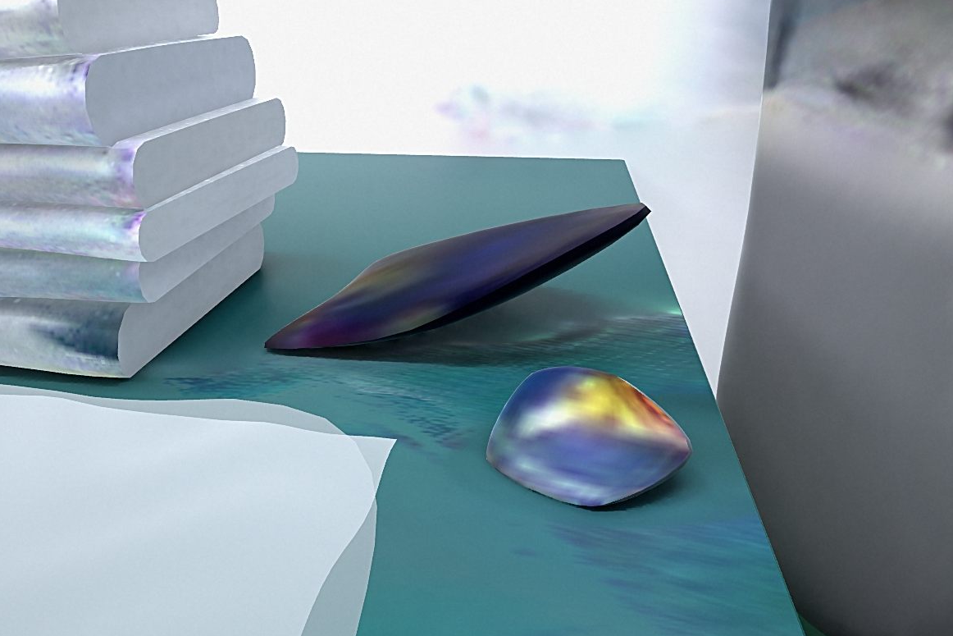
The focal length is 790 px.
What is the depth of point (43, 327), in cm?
57.5
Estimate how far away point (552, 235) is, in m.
0.641
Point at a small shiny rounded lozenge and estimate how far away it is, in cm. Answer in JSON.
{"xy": [574, 447], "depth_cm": 46.2}
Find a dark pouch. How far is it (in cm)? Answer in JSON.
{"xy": [458, 272], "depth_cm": 64.9}
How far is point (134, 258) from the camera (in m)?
0.547
